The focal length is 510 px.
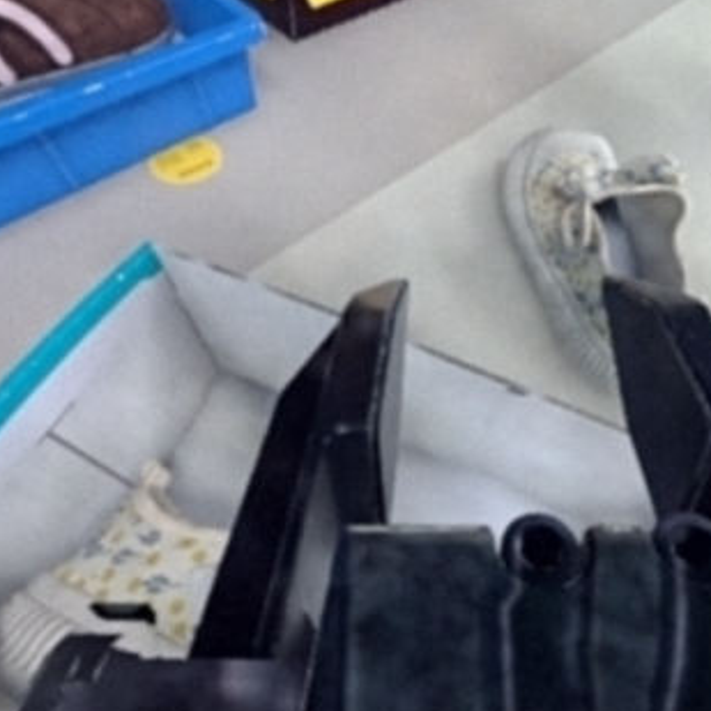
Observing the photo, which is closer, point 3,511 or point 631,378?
point 631,378

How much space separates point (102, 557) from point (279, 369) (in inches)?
3.65

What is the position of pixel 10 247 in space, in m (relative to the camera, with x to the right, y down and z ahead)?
(-0.185, -0.064, 0.328)

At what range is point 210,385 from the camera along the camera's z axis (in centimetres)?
27.2

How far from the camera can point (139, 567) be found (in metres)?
0.19

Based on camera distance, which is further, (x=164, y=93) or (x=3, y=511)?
(x=164, y=93)

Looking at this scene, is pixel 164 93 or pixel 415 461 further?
pixel 164 93

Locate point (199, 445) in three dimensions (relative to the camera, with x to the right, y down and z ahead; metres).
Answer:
(-0.067, 0.040, 0.263)

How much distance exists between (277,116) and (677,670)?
0.40 m

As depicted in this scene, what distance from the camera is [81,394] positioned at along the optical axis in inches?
7.80

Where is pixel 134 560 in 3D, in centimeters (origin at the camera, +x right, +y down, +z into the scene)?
(-6.6, 6.5, 18.9)

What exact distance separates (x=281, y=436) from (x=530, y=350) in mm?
233

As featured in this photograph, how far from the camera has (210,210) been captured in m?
0.34

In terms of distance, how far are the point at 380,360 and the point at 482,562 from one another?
4.3 cm

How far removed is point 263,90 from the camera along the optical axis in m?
0.39

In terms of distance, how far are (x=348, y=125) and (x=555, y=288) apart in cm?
20.0

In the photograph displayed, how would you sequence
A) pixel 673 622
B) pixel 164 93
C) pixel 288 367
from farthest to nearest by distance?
pixel 164 93, pixel 288 367, pixel 673 622

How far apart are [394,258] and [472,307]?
0.188 feet

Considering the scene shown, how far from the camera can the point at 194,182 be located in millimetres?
347

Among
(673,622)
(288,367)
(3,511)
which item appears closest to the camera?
(673,622)

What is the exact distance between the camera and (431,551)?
3.3cm

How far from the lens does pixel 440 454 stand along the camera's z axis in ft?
0.81

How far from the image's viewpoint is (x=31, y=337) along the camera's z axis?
0.30 meters
